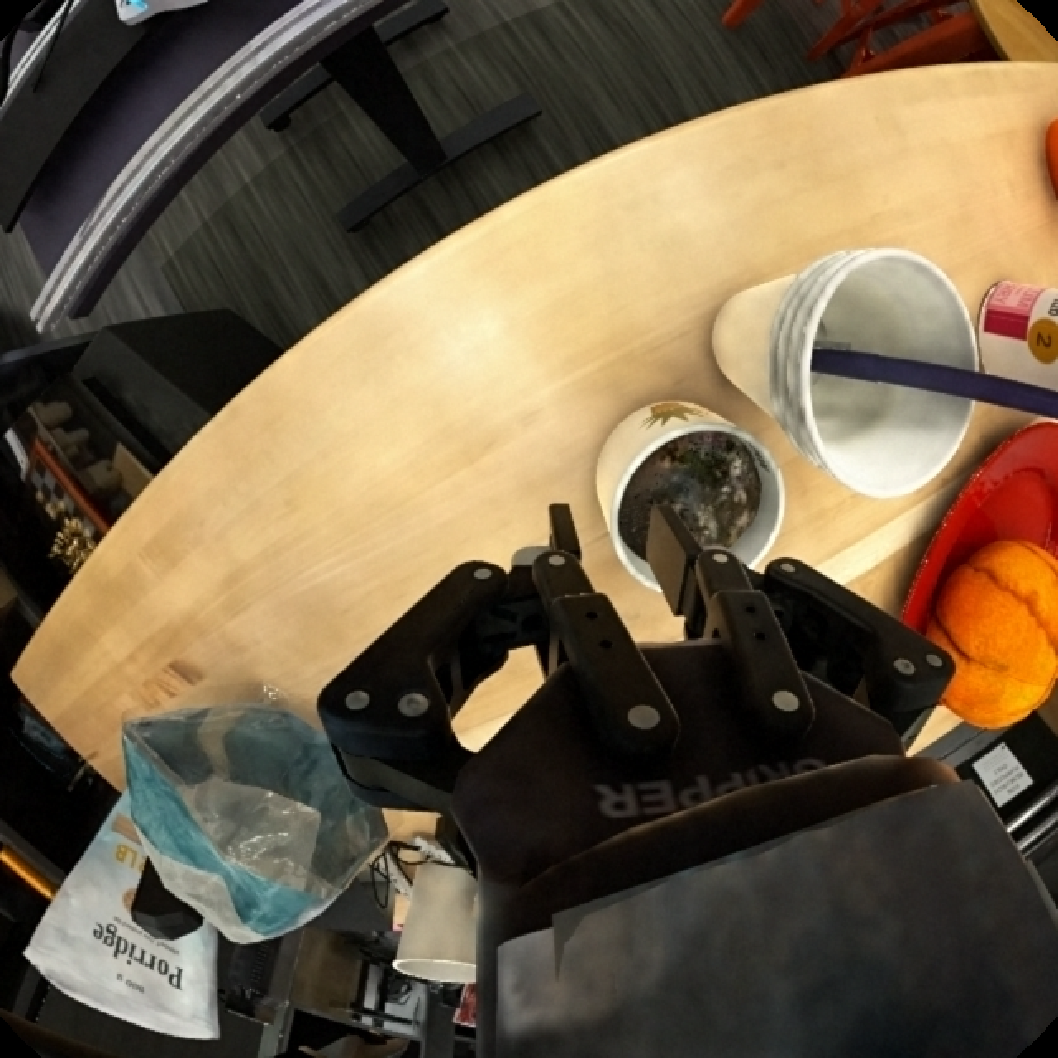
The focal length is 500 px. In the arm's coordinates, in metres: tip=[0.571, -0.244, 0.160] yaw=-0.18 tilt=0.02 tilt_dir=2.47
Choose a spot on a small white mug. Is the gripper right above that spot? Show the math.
Small white mug: at (632, 448)
Spot straight below the gripper: (582, 455)
Offset right in the image ≈ 0.015 m
Offset up in the image ≈ 0.017 m
Image right, in the arm's axes = (cos(yaw), sin(yaw)) = (cos(-0.18), sin(-0.18)) = (0.984, -0.179)
Image up, in the arm's axes = (-sin(yaw), cos(yaw)) = (0.179, 0.984)
Move = offset right × image right + offset up × image up = 0.015 × (0.984, -0.179) + 0.017 × (0.179, 0.984) = (0.018, 0.014) m
New position = tip + move = (0.571, -0.244) + (0.018, 0.014) = (0.589, -0.230) m
Length of the move = √(0.018² + 0.014²) = 0.023 m
Lined up (within 0.02 m)? 0.023 ≥ 0.02, so no
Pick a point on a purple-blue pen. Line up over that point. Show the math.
Purple-blue pen: at (825, 359)
Spot straight below the gripper: (582, 455)
Offset right in the image ≈ 0.087 m
Offset up in the image ≈ 0.064 m
Image right, in the arm's axes = (cos(yaw), sin(yaw)) = (cos(-0.18), sin(-0.18)) = (0.984, -0.179)
Image up, in the arm's axes = (-sin(yaw), cos(yaw)) = (0.179, 0.984)
Move = offset right × image right + offset up × image up = 0.087 × (0.984, -0.179) + 0.064 × (0.179, 0.984) = (0.097, 0.047) m
New position = tip + move = (0.571, -0.244) + (0.097, 0.047) = (0.668, -0.197) m
Length of the move = √(0.097² + 0.047²) = 0.108 m
Lined up before the move (within 0.02 m)? 0.108 ≥ 0.02, so no
